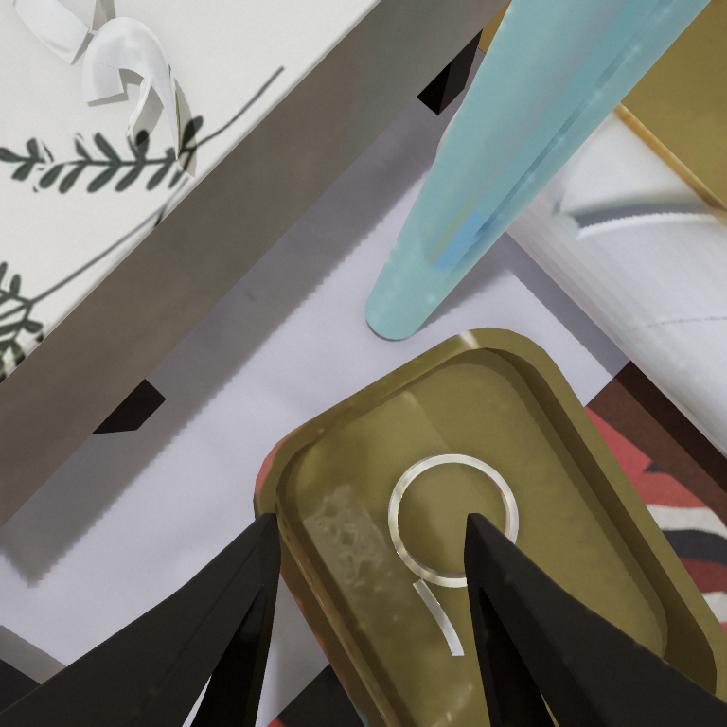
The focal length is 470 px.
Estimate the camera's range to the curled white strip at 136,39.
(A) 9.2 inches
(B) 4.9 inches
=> (B)
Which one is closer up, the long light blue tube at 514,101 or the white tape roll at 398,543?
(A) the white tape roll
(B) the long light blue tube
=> (B)
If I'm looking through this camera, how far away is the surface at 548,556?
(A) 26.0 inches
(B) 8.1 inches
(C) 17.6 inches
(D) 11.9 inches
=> (D)
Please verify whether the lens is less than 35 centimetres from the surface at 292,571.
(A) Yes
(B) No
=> (A)
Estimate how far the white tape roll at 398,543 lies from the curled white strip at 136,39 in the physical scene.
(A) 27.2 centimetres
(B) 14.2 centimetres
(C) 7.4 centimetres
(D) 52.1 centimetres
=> (A)
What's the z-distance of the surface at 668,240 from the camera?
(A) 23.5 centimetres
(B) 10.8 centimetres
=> (A)
